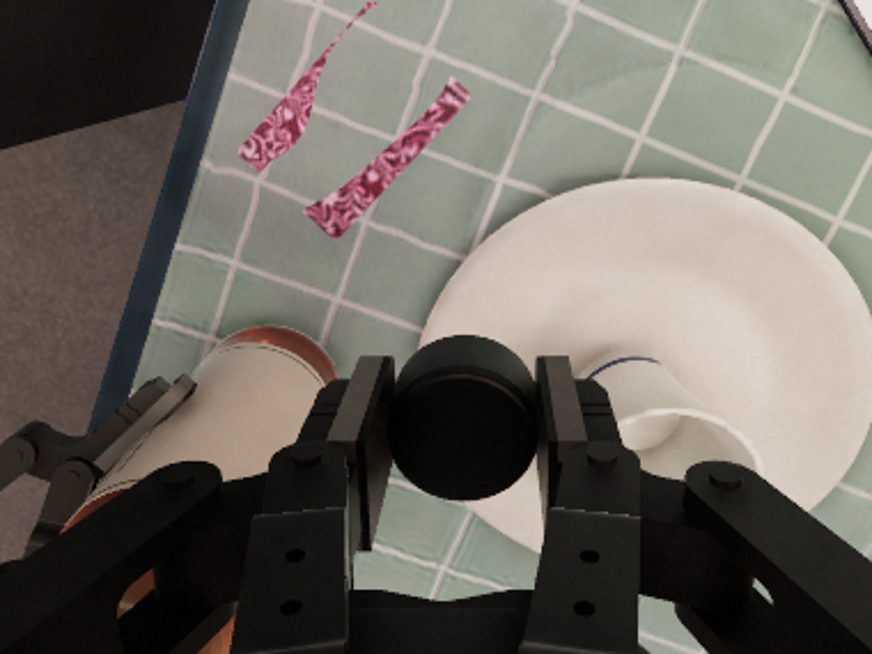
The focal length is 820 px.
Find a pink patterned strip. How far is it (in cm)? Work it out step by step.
Location: (418, 138)
Endpoints: (319, 225), (468, 90)
Span in the image = √((468 − 319)² + (225 − 90)²) = 201 px
Real span ≈ 8.6 cm
Depth = focal length × real span ÷ span in the image = 820 × 8.6 ÷ 201 = 35.1 cm
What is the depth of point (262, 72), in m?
0.336
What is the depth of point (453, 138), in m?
0.344
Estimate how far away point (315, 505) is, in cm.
11.9
